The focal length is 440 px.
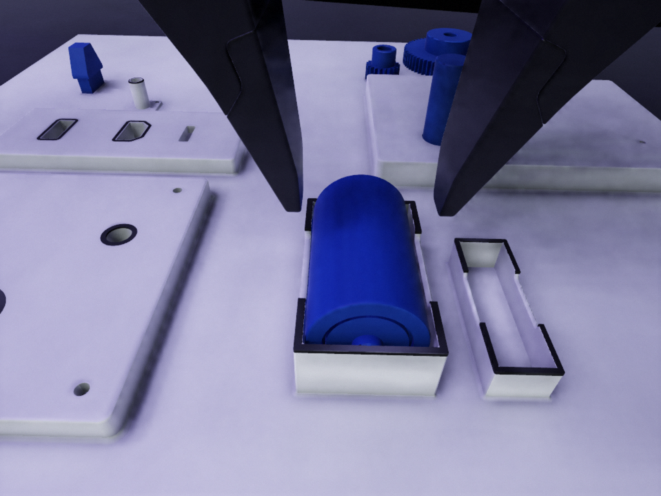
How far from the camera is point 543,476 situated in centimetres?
10.8

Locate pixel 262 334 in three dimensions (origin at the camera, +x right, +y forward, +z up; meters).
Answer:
(-0.021, 0.138, -0.027)

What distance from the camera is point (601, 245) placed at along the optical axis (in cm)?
17.4

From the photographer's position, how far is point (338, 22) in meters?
0.430

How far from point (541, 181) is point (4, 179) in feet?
0.756

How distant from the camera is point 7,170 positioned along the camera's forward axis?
20.6 centimetres

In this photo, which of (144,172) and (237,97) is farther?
(144,172)

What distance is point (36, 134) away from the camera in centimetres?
21.6

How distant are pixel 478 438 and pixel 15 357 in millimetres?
125

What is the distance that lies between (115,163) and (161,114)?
45mm

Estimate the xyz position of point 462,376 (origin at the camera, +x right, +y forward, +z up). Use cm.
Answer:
(3.8, 12.8, -3.7)

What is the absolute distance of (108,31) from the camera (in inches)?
15.45

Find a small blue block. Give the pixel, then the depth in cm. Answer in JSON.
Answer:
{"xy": [81, 66], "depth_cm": 26.4}

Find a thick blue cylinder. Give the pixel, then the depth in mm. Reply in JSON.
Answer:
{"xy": [349, 241], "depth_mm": 123}

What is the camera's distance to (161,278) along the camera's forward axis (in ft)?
0.470

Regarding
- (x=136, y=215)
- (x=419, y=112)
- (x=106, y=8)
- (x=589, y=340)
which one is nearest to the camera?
(x=589, y=340)

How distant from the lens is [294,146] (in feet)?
0.335

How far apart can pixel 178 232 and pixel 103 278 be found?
3.0 cm

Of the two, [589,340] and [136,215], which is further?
[136,215]
